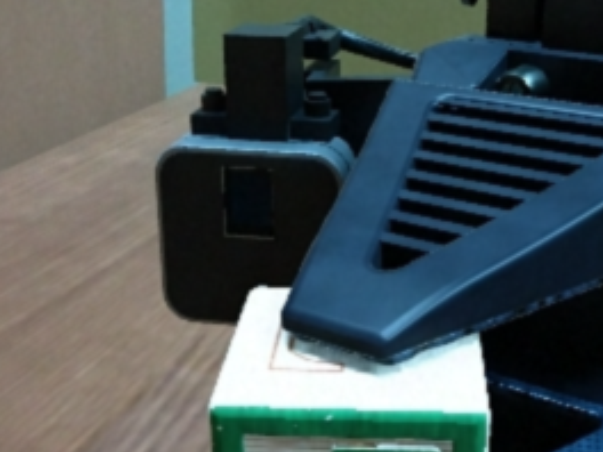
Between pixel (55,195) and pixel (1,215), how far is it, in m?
Roughly 0.050 meters.
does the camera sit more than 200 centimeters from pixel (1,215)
No.
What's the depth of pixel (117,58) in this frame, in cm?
Roughly 87.0 centimeters.
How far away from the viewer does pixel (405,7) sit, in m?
I'd estimate 0.925 meters.
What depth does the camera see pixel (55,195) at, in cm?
The camera is 69.7 centimeters from pixel (55,195).
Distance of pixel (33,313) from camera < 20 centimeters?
No.
